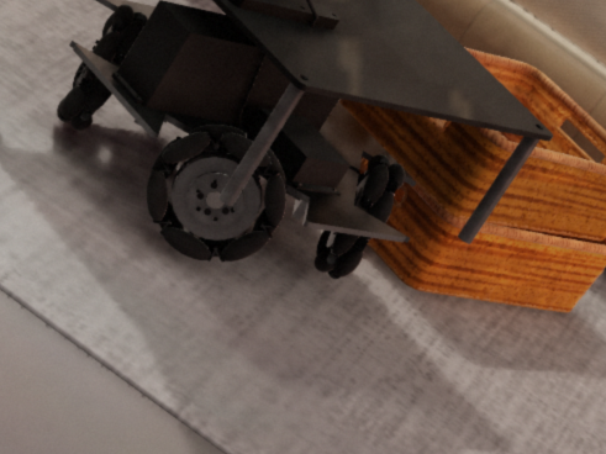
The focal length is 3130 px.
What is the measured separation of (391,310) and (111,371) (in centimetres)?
69.8

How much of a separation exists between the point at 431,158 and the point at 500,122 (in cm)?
31.3

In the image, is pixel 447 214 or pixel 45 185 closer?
pixel 45 185

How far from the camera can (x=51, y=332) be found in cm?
358.0

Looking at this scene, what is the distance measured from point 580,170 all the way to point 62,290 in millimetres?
958

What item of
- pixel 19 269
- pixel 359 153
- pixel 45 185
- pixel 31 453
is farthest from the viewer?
pixel 359 153

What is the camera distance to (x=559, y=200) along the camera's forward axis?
4.361 metres

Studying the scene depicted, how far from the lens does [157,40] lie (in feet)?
12.676

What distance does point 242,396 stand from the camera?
3695 millimetres

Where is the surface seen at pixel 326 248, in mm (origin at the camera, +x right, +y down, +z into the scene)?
(31, 29, 4129)

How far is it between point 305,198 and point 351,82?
20.8cm

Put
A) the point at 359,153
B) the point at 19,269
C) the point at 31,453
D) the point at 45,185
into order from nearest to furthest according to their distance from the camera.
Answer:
the point at 31,453 → the point at 19,269 → the point at 45,185 → the point at 359,153

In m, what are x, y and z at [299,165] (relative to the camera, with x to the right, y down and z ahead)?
(-0.005, -0.077, 3.917)

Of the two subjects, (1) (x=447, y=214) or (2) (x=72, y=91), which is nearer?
(2) (x=72, y=91)

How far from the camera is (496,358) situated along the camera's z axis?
13.933 feet

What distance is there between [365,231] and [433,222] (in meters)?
0.348

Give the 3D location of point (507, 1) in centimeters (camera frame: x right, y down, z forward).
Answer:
(31.3, -34.4, 477.5)

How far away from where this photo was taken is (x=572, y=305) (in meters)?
4.541

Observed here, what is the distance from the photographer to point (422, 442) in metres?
3.870

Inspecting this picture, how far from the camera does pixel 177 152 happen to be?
3850 mm

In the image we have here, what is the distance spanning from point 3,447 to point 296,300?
2.705ft

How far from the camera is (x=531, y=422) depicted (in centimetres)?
411.9

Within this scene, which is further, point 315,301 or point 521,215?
point 521,215
